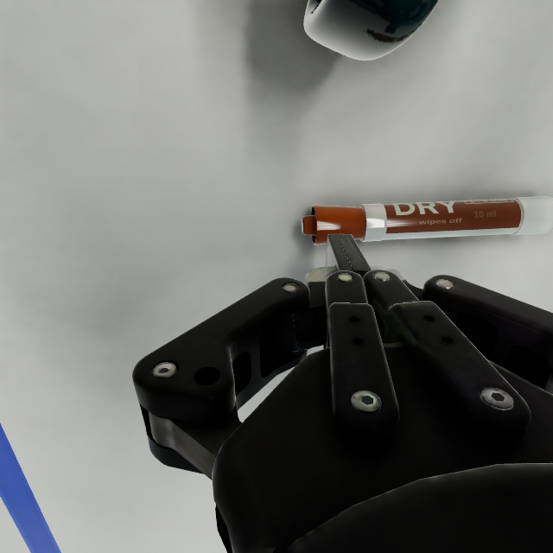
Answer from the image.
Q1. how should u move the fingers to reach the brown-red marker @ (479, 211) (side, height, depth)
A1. right: 69 mm, up: 14 mm, forward: 17 mm

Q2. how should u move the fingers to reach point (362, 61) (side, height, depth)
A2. right: 11 mm, up: 75 mm, forward: 32 mm

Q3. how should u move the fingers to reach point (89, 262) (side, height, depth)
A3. left: 123 mm, down: 16 mm, forward: 30 mm

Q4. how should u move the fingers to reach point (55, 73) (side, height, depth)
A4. left: 117 mm, up: 70 mm, forward: 30 mm

